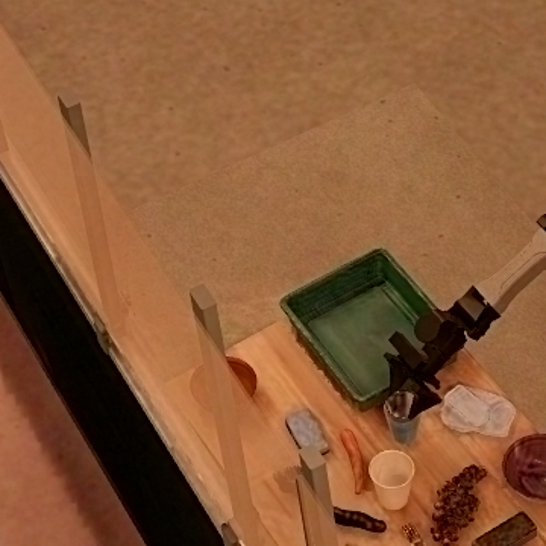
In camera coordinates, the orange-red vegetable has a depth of 4.05 m.
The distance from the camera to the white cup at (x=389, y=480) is 3.99 m.
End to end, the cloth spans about 0.15 m.
